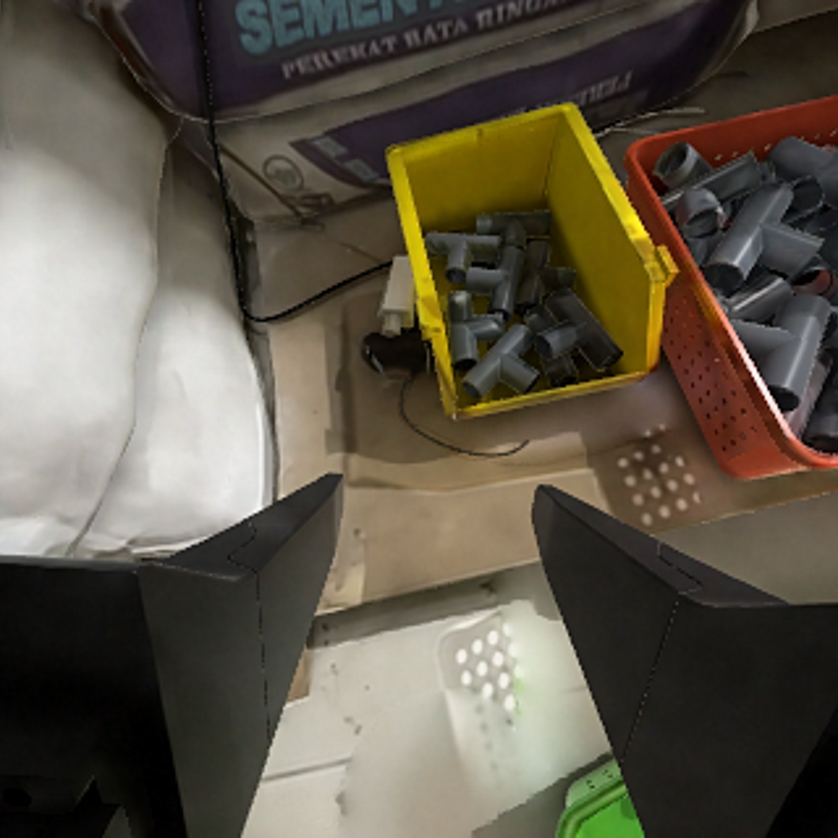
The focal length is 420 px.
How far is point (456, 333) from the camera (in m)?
0.330
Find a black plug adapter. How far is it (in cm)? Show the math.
Location: (412, 362)
Edges: (369, 356), (429, 356)
Span in the image = 429 - 369 = 60 px
True span ≈ 4.8 cm
Depth = focal length · true span / span in the image = 420 · 4.8 / 60 = 33.6 cm
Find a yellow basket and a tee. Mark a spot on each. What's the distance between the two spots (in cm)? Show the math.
Yellow basket: pixel (601, 210), depth ≈ 28.7 cm
Tee: pixel (577, 320), depth ≈ 29.8 cm
Difference across the image ≈ 7.4 cm
Depth difference = 29.8 - 28.7 = 1.1 cm
Straight-line distance = √(difference across the image² + depth difference²) = √(7.4² + 1.1²) = 7.5 cm
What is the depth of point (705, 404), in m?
0.282
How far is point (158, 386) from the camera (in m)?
0.322
